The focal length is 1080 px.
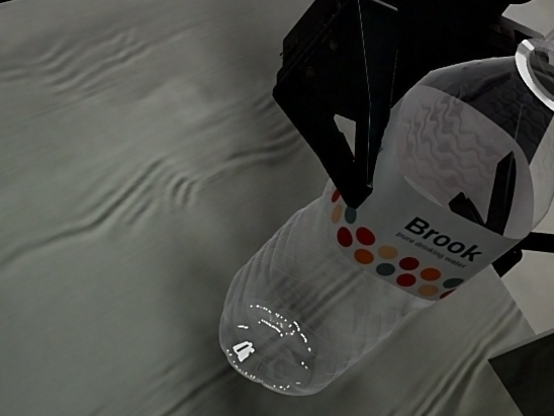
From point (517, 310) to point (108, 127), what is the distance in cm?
35.9

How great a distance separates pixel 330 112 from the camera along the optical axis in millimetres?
457

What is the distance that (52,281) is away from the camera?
19.35 inches

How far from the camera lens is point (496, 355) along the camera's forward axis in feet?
2.372

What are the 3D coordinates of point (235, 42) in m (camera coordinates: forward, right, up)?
(0.680, -0.026, 0.105)

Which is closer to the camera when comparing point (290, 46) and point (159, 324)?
point (290, 46)

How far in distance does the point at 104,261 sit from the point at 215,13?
222mm

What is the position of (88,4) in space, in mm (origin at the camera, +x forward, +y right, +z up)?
(594, -105, 113)

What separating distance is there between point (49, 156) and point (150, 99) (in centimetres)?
9.1

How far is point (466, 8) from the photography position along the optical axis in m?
0.459

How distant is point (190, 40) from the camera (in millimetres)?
647

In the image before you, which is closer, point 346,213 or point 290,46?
point 346,213

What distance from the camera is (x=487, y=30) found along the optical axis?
0.458m

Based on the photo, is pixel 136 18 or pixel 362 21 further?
pixel 136 18

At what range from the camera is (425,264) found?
420 millimetres

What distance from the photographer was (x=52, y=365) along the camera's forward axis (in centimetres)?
47.2
